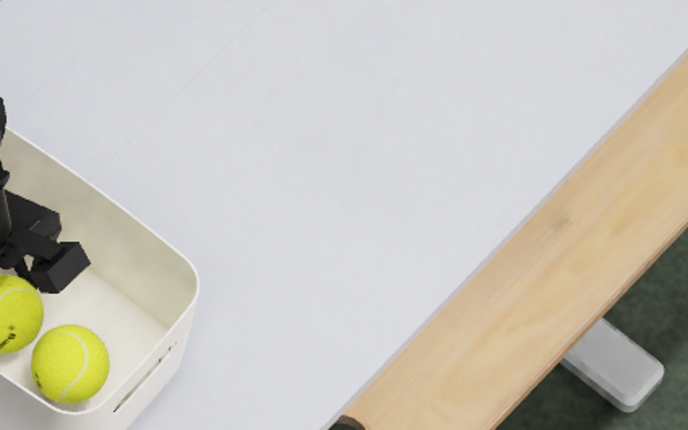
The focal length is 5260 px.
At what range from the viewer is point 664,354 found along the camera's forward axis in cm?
520.3

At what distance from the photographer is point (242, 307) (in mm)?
4493

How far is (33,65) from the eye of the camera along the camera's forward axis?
180.56 inches

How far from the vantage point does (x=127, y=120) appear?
456.8 cm

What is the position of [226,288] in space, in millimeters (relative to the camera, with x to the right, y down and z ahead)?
(-101, 62, 4500)

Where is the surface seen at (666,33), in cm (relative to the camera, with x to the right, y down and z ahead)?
(28.5, -16.1, 464.8)

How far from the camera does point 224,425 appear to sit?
444.0 centimetres

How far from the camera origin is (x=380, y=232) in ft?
14.880

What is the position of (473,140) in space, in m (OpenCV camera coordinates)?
(0.112, -0.065, 4.584)

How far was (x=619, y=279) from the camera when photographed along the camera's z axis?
179.30 inches

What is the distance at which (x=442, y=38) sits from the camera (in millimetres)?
4629

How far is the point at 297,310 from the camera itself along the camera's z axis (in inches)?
176.98
